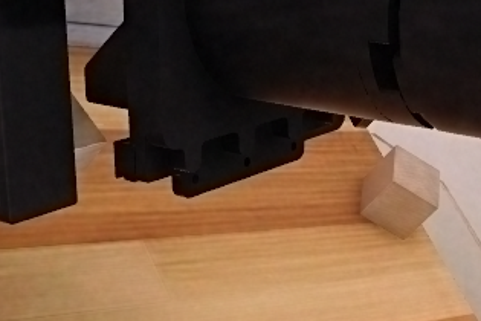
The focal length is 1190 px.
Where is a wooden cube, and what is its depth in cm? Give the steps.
Position in the image: (408, 193)
Opposite edges: (380, 226), (421, 160)
Apparent span = √((421 - 380)² + (226 - 160)²) = 78 px
True span ≈ 4.0 cm
Distance = focal length · true span / apparent span = 1190 · 4.0 / 78 = 61.0 cm
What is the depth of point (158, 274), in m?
0.497
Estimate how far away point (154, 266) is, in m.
0.498
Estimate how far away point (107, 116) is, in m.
0.534
